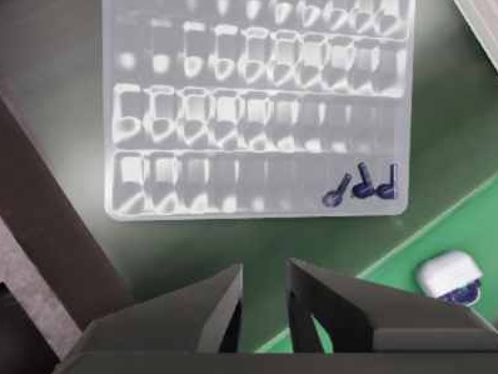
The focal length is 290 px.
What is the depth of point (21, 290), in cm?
15.4
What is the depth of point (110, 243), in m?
0.235
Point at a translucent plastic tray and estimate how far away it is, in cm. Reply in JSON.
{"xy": [259, 21], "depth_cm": 24.5}
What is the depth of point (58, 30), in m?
0.220
